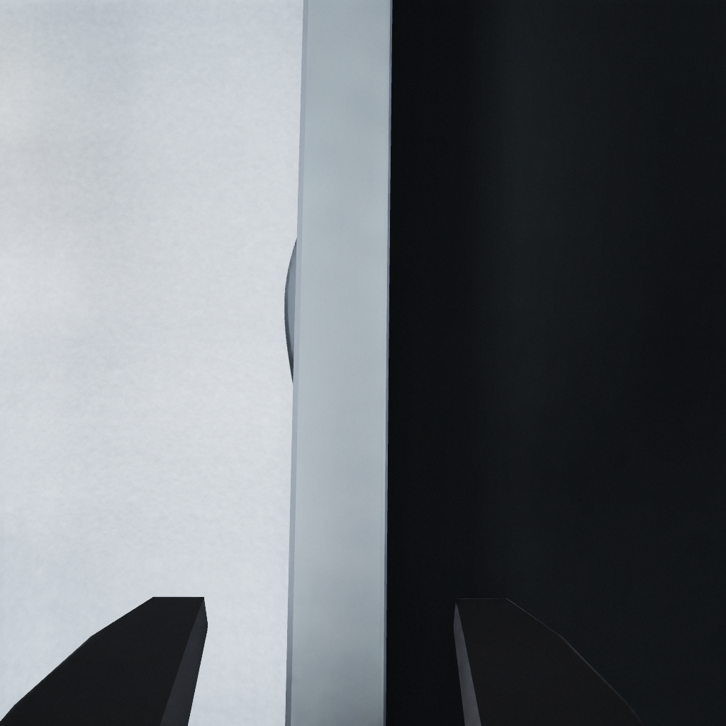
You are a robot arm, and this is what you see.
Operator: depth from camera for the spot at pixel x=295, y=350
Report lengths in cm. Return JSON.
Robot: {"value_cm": 11.3}
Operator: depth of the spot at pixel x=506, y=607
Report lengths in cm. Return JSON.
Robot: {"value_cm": 12.0}
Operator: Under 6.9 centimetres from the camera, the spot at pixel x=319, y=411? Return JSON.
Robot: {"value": false}
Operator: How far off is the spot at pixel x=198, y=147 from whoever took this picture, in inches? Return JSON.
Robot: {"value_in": 9.1}
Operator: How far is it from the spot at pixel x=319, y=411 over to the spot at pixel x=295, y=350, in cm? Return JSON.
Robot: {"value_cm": 1.1}
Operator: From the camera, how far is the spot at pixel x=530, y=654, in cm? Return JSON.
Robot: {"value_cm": 10.9}
